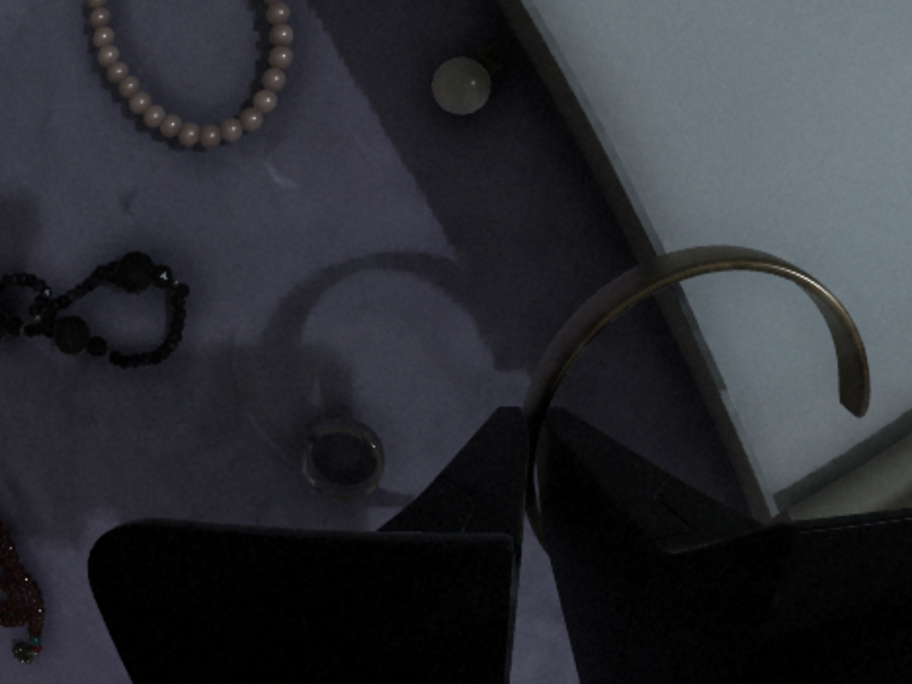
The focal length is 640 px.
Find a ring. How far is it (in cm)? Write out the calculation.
Location: (338, 491)
Opposite edges: (300, 459), (384, 459)
Apparent size = 384 − 300 = 84 px
True size ≈ 2.2 cm
Depth = focal length × true size / apparent size = 640 × 2.2 / 84 = 16.8 cm
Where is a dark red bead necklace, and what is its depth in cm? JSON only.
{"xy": [6, 561], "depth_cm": 17.2}
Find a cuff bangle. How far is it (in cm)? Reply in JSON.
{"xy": [627, 282], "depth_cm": 9.5}
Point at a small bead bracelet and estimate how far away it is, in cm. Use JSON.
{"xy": [264, 96], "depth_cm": 13.2}
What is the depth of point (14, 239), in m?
0.143
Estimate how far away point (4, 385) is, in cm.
15.6
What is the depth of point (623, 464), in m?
0.080
